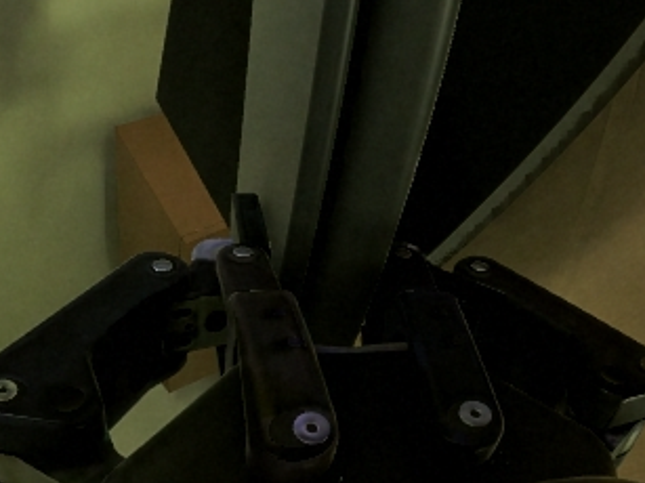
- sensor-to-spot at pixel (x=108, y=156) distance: 157 cm
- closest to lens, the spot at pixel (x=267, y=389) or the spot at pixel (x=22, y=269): the spot at pixel (x=267, y=389)
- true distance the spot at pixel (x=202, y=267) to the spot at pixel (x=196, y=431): 5 cm
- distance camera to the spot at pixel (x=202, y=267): 13 cm
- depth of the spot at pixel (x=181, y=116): 57 cm
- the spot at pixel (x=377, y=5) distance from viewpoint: 8 cm
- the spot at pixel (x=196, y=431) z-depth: 8 cm
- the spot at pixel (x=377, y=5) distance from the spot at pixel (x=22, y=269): 196 cm
